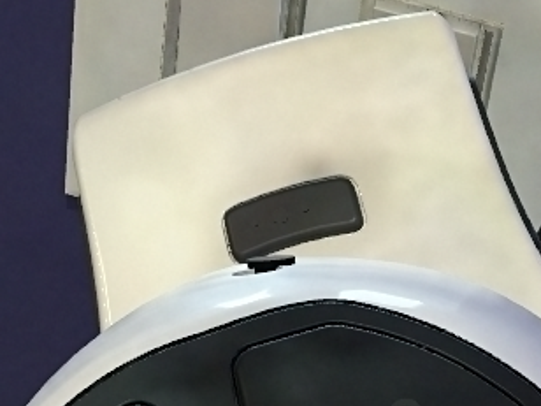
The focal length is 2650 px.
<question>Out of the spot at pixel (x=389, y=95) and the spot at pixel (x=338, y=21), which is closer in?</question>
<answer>spot at pixel (x=389, y=95)</answer>
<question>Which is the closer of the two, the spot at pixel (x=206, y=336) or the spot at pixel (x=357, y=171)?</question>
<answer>spot at pixel (x=206, y=336)</answer>
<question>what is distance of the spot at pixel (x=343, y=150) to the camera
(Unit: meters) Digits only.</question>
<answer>0.408</answer>
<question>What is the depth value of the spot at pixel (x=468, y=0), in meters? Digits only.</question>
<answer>0.596</answer>
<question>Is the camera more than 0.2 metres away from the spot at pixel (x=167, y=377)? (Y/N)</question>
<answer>Y</answer>
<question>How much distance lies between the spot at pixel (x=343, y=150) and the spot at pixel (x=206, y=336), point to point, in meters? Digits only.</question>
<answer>0.143</answer>
